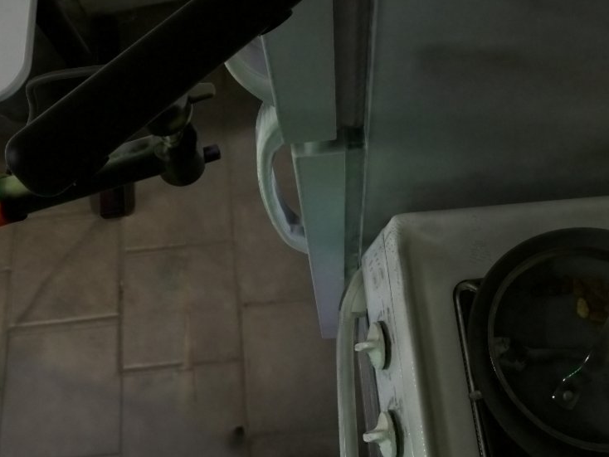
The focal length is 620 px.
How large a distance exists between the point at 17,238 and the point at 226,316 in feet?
2.092

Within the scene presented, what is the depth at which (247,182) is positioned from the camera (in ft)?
5.519

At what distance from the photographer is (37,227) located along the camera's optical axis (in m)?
1.678

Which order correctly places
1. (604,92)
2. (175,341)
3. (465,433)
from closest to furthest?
(604,92) → (465,433) → (175,341)

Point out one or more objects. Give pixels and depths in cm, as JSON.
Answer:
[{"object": "clear pot lid", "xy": [582, 326], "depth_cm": 53.5}, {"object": "burner knob", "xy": [379, 331], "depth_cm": 65.8}]

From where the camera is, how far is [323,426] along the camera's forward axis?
4.783ft

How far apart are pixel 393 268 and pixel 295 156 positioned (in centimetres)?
16.5

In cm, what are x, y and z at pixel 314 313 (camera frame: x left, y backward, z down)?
(-2.3, -154.8, 20.9)

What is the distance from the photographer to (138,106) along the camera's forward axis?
278mm

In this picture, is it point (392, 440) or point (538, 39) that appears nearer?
point (538, 39)

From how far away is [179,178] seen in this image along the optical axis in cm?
39.7

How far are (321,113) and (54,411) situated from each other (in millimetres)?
1302

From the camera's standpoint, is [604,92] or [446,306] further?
[446,306]

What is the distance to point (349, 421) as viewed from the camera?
0.709 m

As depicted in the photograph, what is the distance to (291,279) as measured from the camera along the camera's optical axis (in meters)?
1.581

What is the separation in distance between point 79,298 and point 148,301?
18.8cm

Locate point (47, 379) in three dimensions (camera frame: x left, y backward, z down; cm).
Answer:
(64.3, -153.3, 37.7)

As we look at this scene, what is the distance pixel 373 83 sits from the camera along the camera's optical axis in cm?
46.6
